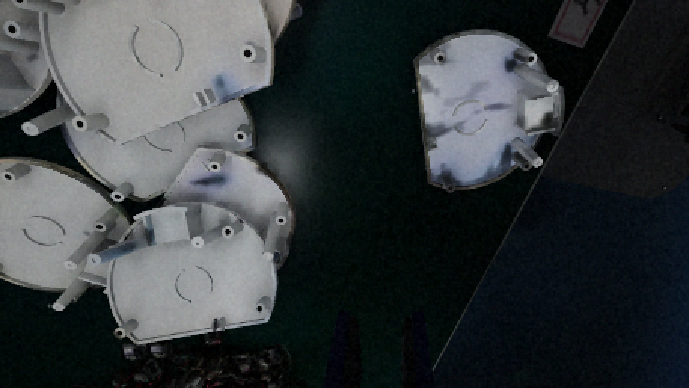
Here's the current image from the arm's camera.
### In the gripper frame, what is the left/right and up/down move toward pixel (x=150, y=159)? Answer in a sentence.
To line the gripper up with pixel (x=150, y=159) in its own frame, it should move 0.115 m left and 0.017 m up.

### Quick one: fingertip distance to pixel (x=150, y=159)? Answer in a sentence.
From the fingertips, the distance to pixel (x=150, y=159) comes to 0.144 m.

